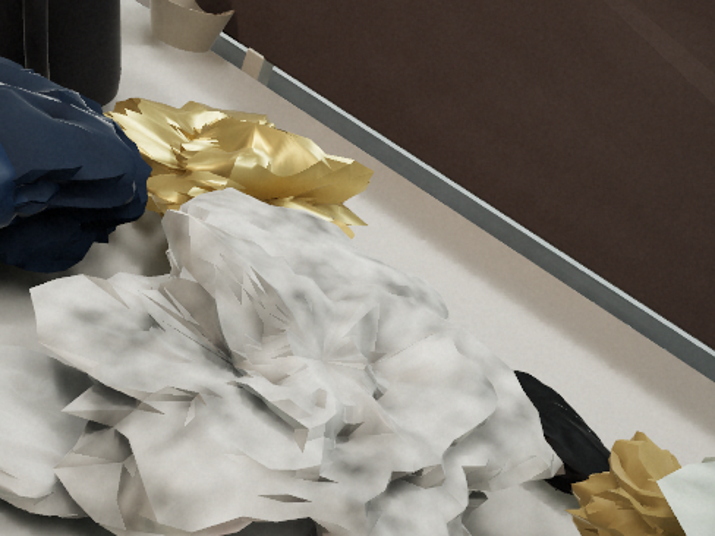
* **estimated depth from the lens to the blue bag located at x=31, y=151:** 494 millimeters
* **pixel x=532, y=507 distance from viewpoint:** 527 millimeters
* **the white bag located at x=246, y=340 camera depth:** 444 millimeters
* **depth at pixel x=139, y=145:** 613 millimeters
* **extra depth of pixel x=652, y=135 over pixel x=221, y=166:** 122 millimeters
